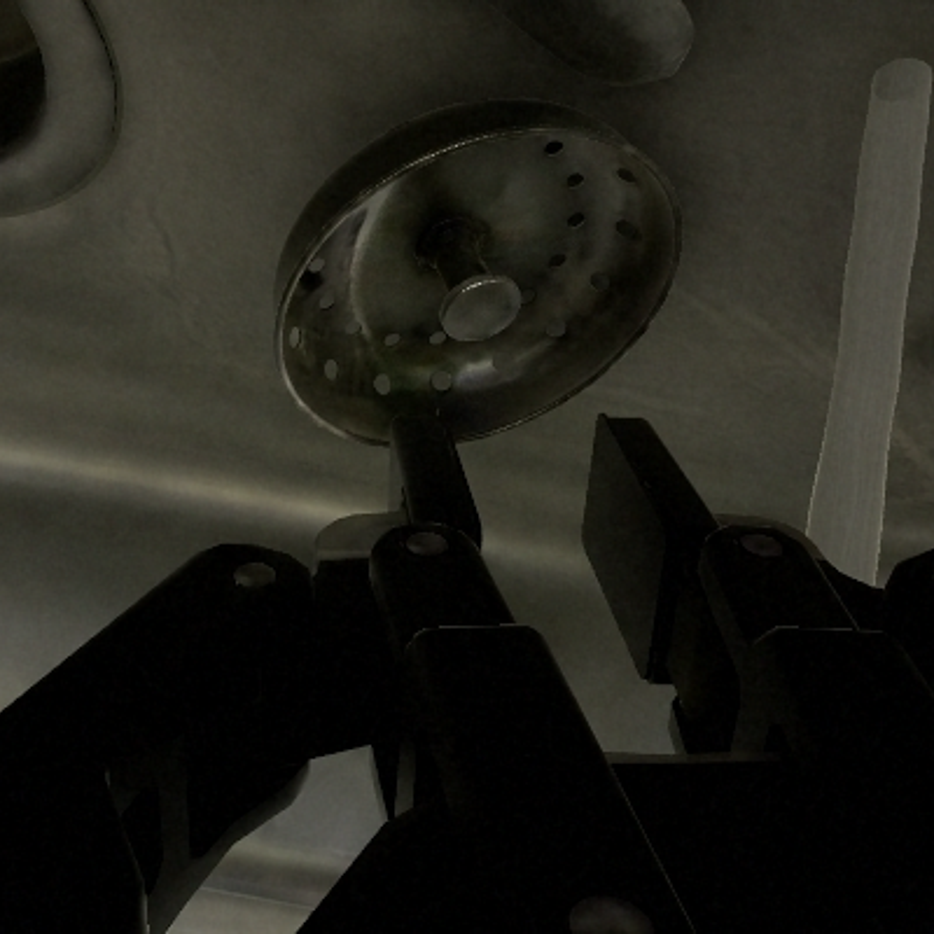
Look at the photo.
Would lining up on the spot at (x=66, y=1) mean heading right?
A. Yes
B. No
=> B
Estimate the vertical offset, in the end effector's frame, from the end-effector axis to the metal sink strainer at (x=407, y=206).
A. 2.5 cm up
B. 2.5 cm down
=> A
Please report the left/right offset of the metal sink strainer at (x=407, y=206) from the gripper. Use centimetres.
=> 1.2 cm to the left
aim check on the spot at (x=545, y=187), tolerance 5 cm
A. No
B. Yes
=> B
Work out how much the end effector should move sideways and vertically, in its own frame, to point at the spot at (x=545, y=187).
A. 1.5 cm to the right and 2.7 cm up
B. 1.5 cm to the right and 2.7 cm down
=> A
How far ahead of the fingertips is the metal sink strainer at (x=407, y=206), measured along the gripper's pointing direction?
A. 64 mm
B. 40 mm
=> A
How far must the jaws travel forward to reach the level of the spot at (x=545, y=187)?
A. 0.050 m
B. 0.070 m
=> B
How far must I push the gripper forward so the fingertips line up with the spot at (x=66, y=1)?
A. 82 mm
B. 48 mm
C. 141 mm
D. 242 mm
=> A
